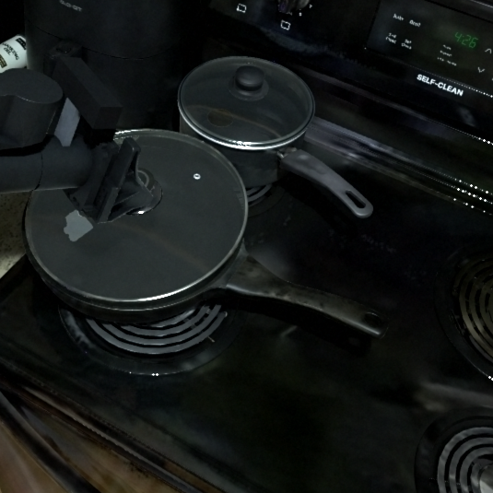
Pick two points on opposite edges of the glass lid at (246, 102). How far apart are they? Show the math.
Real span ≈ 19.6 cm
Edge pixels: (177, 102), (315, 102)
Apparent span = 315 − 177 = 138 px
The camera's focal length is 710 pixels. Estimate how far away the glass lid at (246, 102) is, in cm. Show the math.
Depth = focal length × real span ÷ apparent span = 710 × 19.6 ÷ 138 = 100.8 cm
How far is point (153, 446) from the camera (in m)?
0.732
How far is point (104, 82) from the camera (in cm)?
107.5
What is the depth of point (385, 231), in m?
0.993
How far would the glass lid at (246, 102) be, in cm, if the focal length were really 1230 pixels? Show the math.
Depth = focal length × real span ÷ apparent span = 1230 × 19.6 ÷ 138 = 174.7 cm
